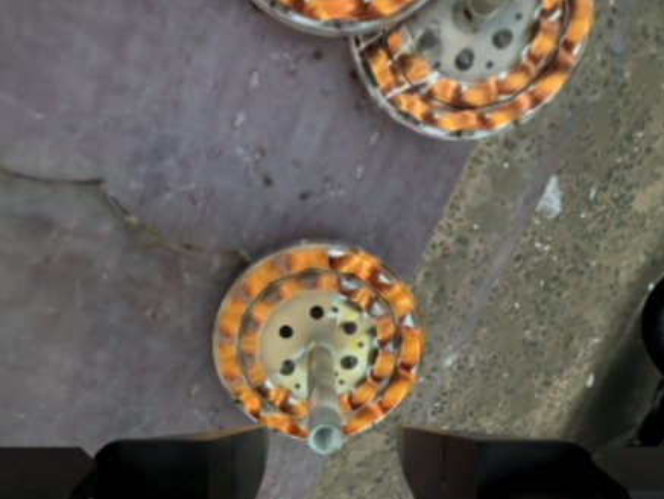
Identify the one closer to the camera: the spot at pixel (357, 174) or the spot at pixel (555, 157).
the spot at pixel (357, 174)
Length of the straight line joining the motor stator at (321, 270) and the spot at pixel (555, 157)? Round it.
146 cm
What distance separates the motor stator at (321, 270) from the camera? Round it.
25 cm
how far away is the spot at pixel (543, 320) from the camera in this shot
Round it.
169 cm
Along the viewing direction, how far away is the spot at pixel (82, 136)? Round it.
22 cm
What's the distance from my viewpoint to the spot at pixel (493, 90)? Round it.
23 cm
